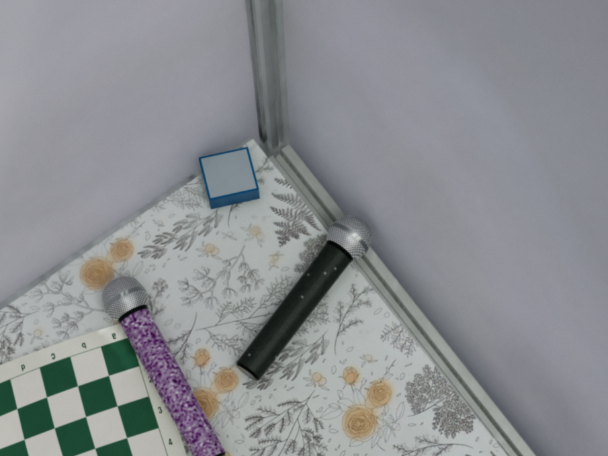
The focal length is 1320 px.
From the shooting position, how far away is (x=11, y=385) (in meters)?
1.528

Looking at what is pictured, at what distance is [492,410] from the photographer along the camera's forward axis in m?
1.544

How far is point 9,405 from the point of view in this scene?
1.520 metres

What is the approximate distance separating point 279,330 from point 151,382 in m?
0.161

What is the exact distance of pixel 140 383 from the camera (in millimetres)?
1526

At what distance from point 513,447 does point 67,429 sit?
0.518m

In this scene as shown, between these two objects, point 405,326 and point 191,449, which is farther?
point 405,326

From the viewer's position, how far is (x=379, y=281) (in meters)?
1.611

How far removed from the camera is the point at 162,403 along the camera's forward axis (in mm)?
1519

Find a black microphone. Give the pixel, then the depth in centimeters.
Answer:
(340, 244), 154.7 centimeters

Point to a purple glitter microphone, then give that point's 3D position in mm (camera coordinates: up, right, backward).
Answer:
[183, 401], at (-196, -136, -1485)

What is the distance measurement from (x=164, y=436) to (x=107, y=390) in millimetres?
87

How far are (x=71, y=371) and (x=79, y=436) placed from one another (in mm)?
78

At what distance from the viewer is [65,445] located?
1.504 meters

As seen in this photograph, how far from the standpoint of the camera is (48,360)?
1.538 m

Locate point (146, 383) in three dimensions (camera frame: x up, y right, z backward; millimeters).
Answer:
(-180, -183, -1526)

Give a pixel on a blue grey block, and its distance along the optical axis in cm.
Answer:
(227, 188), 158.1 cm

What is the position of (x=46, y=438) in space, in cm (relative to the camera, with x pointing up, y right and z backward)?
(-24.1, -29.4, -150.7)

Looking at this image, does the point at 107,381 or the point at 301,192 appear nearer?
the point at 107,381
